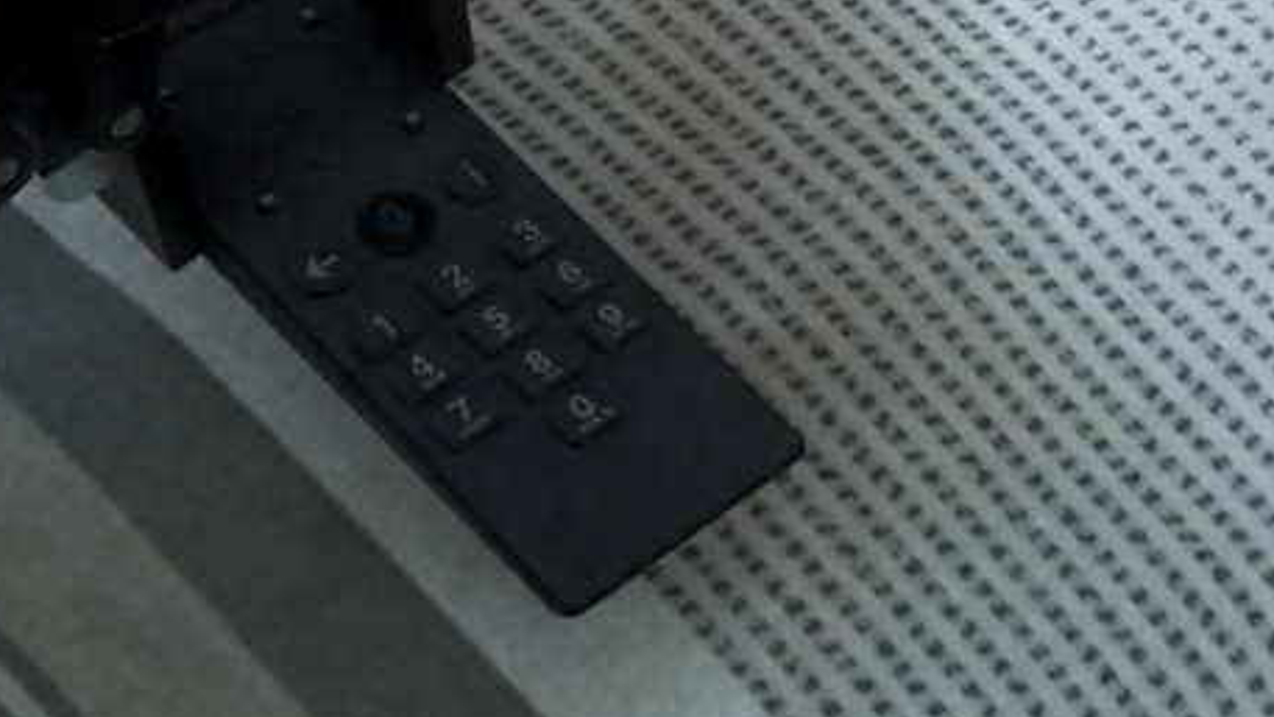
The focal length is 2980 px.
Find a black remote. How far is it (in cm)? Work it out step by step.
Location: (511, 350)
Opposite edges: (312, 369), (522, 159)
Size in the image = sqrt((522 - 312)^2 + (369 - 159)^2) = 297 px
Real size ≈ 4.6 cm
Distance = focal length * real size / size in the image = 2980 * 4.6 / 297 = 46.2 cm
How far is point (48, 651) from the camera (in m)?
0.437
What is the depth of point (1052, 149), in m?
0.514
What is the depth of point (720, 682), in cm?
44.0
